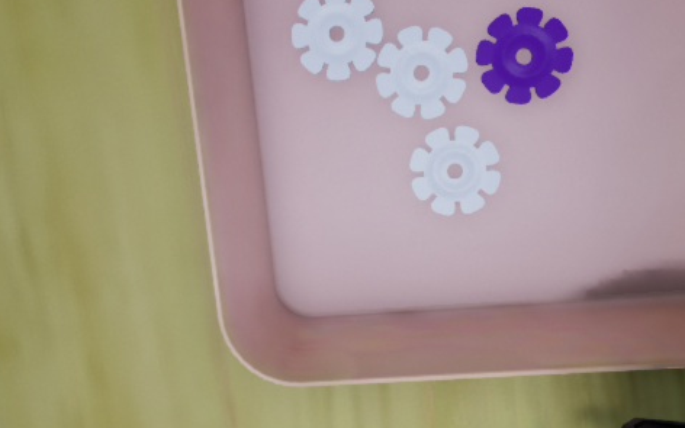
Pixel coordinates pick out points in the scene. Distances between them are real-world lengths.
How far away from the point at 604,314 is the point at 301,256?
108 mm

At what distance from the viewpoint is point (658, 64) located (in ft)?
0.633

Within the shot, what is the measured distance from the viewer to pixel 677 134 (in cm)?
19.5

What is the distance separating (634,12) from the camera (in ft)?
0.629

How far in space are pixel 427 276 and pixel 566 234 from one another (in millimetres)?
51

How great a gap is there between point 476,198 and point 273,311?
84 mm

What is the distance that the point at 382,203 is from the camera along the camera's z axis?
0.694 ft

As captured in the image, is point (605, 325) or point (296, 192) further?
point (296, 192)

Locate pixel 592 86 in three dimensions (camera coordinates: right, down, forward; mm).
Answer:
(85, -44, 197)

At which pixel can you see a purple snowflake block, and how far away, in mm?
(547, 41), 195 mm

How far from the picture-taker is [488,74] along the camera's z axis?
0.198 m

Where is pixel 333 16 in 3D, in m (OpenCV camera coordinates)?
(-0.003, -0.069, 0.203)

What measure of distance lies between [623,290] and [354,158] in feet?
0.349

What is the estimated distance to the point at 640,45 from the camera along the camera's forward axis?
0.633 ft

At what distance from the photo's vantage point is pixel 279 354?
0.196 m

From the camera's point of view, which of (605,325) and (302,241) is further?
(302,241)

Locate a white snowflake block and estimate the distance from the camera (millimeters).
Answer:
(315, 38), 205 millimeters

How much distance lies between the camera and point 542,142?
201mm
